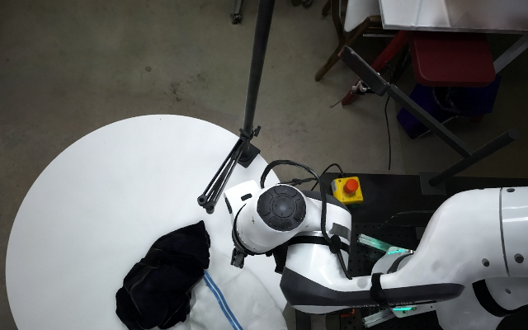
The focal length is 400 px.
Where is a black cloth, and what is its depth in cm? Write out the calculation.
Pixel: (169, 271)
Edges: (139, 261), (193, 288)
Span in the image = √((193 - 139)² + (288 - 261)²) = 60 px
True span ≈ 18.4 cm
Distance from the camera = focal length × true span / span in the image = 400 × 18.4 / 60 = 122.7 cm
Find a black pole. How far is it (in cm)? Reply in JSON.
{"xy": [264, 14], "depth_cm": 69.2}
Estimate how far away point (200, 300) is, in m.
1.189
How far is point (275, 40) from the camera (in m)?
2.397
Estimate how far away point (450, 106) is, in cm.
199.3
